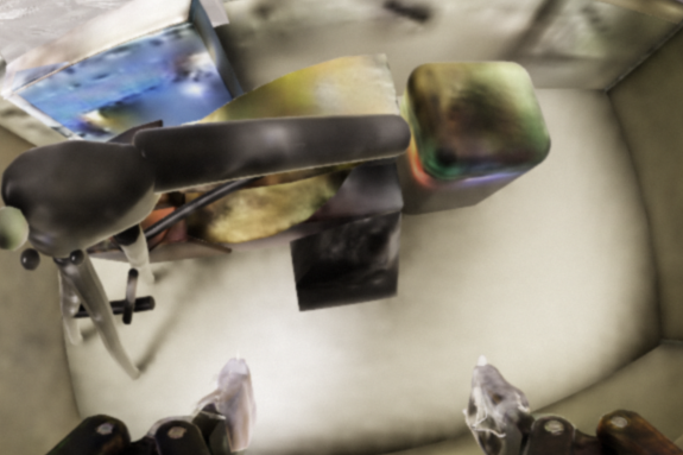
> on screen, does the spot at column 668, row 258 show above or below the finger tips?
The spot at column 668, row 258 appears above the finger tips in the shot.
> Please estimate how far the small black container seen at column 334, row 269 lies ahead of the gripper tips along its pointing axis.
Something like 4.6 cm.
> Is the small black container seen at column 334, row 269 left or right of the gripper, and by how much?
Roughly 1.2 cm left for the small black container seen at column 334, row 269.
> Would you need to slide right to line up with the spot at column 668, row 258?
Yes.
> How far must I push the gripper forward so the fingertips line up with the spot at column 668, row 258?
Roughly 14.3 cm ahead of the tips.
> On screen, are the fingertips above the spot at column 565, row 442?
Yes.
